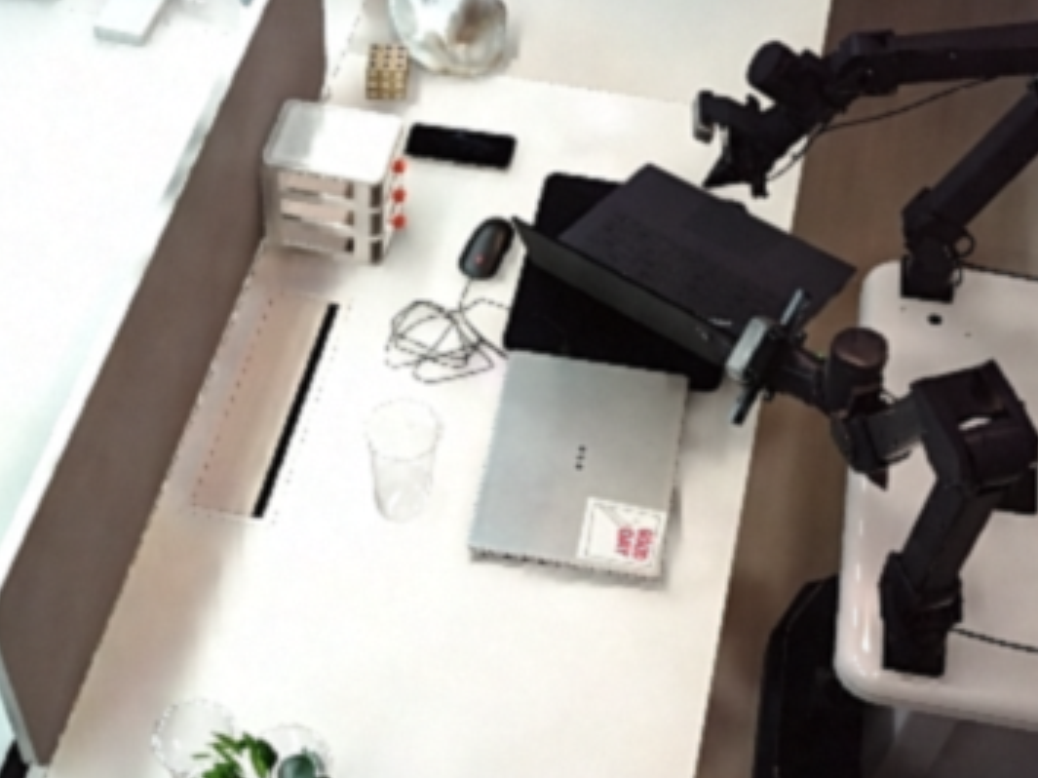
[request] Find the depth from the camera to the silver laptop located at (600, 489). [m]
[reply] 2.21 metres
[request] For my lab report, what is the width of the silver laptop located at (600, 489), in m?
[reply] 0.23 metres
